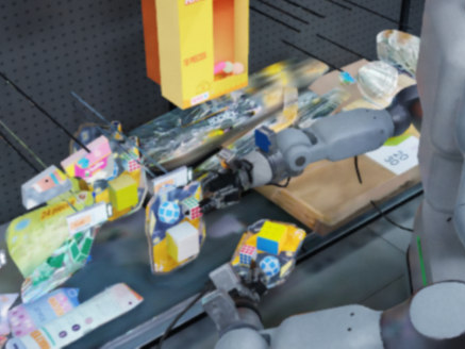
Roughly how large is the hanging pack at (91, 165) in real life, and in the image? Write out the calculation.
Physical span ≈ 8.1 cm
Edges: (75, 176), (111, 152)
Span in the image = √((111 − 75)² + (176 − 152)²) = 43 px
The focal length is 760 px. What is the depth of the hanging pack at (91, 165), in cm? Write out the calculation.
Depth = focal length × physical span ÷ span in the image = 760 × 8.1 ÷ 43 = 143.2 cm
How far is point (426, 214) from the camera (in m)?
1.734
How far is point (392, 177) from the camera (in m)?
1.894
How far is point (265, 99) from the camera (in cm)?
198.2
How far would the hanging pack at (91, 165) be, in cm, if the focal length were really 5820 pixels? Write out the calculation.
Depth = focal length × physical span ÷ span in the image = 5820 × 8.1 ÷ 43 = 1096.3 cm
